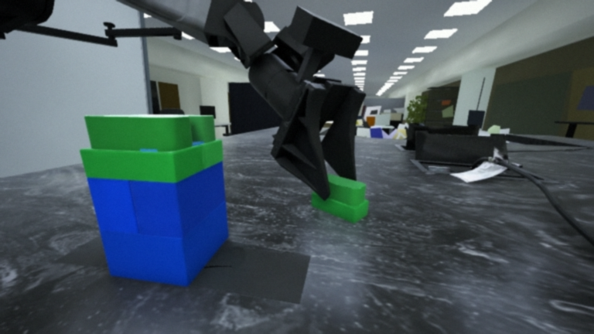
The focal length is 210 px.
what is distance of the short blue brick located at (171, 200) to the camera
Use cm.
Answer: 13.4 cm.
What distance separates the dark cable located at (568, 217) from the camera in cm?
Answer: 23.0 cm.
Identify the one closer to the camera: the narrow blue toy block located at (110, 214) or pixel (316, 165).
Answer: The narrow blue toy block located at (110, 214).
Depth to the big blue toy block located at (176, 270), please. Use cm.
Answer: 14.7 cm.
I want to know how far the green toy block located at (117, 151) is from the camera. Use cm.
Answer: 13.0 cm.
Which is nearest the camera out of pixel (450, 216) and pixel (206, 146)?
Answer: Pixel (206, 146).
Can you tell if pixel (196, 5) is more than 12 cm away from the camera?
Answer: Yes.
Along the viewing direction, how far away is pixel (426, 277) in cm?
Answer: 16.1 cm.
